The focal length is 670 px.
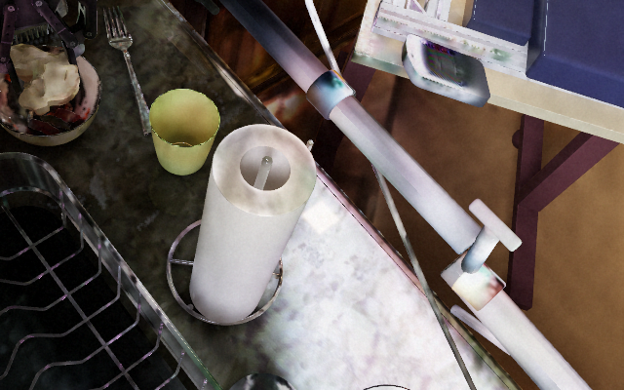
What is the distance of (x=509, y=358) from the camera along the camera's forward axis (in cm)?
177.6

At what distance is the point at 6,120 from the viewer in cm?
75.1

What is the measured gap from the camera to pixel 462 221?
18.29 inches

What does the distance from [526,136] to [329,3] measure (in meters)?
0.725

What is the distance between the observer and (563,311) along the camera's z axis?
1876mm

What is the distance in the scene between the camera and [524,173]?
6.361ft

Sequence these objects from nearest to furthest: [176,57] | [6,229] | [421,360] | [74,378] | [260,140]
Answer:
[260,140], [74,378], [6,229], [421,360], [176,57]

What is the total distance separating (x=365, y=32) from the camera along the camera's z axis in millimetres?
1115

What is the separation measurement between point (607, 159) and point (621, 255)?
0.344 metres

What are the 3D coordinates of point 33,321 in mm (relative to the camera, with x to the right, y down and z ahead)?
(-276, 125, 661)

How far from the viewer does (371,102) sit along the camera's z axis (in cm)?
207.1

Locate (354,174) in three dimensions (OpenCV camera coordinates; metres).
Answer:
(0.123, -0.061, 1.938)

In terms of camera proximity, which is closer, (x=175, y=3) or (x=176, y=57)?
(x=176, y=57)

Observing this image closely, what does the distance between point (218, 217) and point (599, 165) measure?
1929 mm

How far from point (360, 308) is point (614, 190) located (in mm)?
1641

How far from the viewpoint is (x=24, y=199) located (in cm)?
73.4
